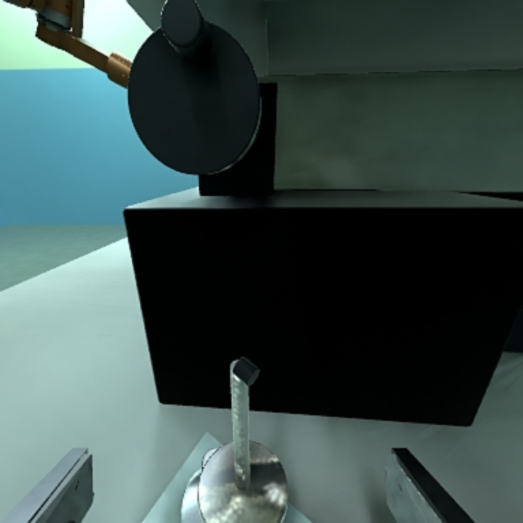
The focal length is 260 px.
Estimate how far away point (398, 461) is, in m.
0.07
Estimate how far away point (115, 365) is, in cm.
20.9
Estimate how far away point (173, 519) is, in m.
0.12
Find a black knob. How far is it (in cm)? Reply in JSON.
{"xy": [199, 112], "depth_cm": 9.5}
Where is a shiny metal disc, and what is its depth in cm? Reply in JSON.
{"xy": [256, 486], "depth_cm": 9.9}
